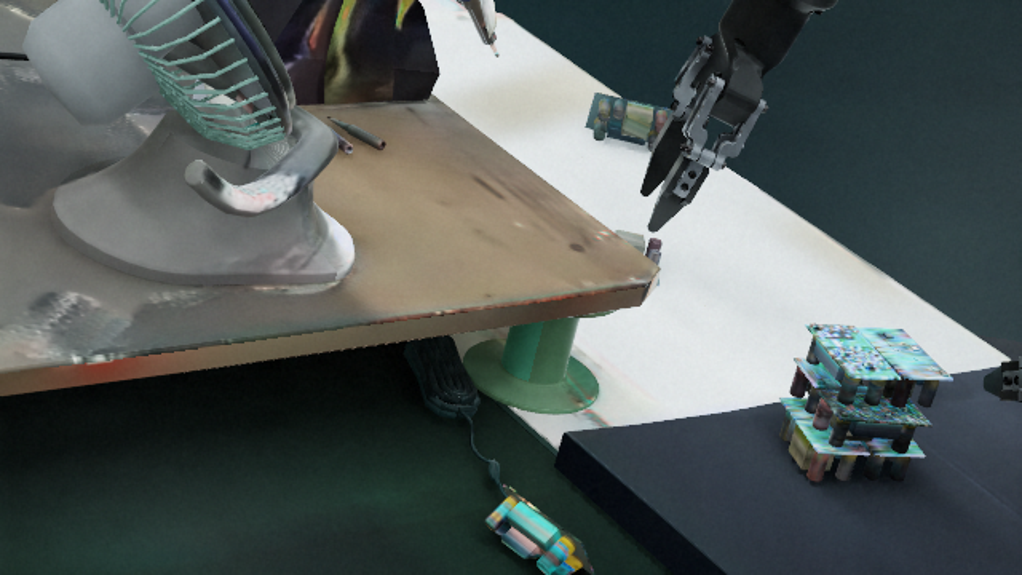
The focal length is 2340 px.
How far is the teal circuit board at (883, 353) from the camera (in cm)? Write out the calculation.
Real size ≈ 6.4 cm
Endpoints: (857, 327), (932, 402)
Size in the image = √((932 − 857)² + (402 − 327)²) = 106 px
Distance from the camera = focal length × real size ÷ size in the image = 2340 × 6.4 ÷ 106 = 141.3 cm
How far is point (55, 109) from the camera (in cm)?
142.5
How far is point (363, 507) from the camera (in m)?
1.269
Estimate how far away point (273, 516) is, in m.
1.240
